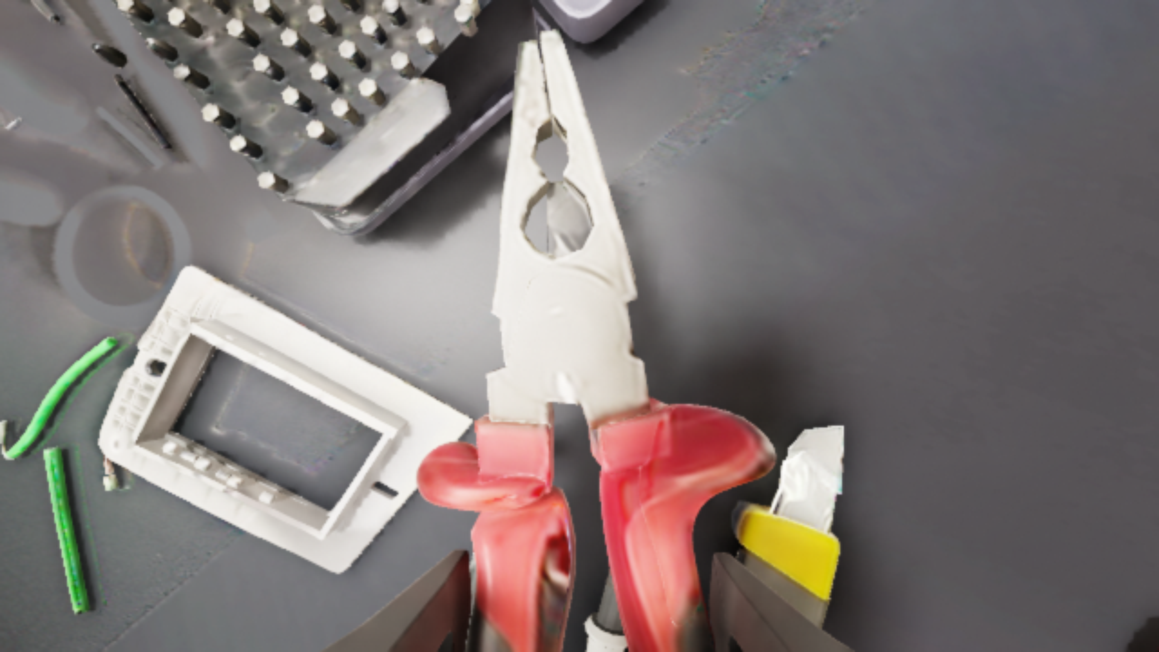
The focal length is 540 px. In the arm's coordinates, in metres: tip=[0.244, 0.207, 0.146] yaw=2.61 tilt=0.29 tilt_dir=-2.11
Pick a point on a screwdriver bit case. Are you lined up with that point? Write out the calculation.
Screwdriver bit case: pixel (402, 194)
Going straight down, the gripper lands at: (589, 476)
Offset right in the image ≈ -0.058 m
Offset up in the image ≈ 0.090 m
Image right, in the arm's axes = (cos(yaw), sin(yaw)) = (cos(2.61), sin(2.61)) = (-0.862, 0.507)
Image up, in the arm's axes = (-sin(yaw), cos(yaw)) = (-0.507, -0.862)
Move = offset right × image right + offset up × image up = -0.058 × (-0.862, 0.507) + 0.090 × (-0.507, -0.862) = (0.004, -0.107) m
Target = tip + move = (0.244, 0.207) + (0.004, -0.107) = (0.248, 0.100) m
Length of the move = √(0.004² + (-0.107)²) = 0.107 m
Lined up (within 0.02 m)? 0.107 ≥ 0.02, so no
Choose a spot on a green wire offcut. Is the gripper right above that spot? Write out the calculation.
Green wire offcut: pixel (64, 518)
Going straight down, the gripper lands at: (589, 476)
Offset right in the image ≈ -0.172 m
Offset up in the image ≈ -0.014 m
Image right, in the arm's axes = (cos(yaw), sin(yaw)) = (cos(2.61), sin(2.61)) = (-0.862, 0.507)
Image up, in the arm's axes = (-sin(yaw), cos(yaw)) = (-0.507, -0.862)
Move = offset right × image right + offset up × image up = -0.172 × (-0.862, 0.507) + (-0.014) × (-0.507, -0.862) = (0.155, -0.075) m
Target = tip + move = (0.244, 0.207) + (0.155, -0.075) = (0.399, 0.132) m
Length of the move = √(0.155² + (-0.075)²) = 0.172 m
Lined up (within 0.02 m)? 0.172 ≥ 0.02, so no
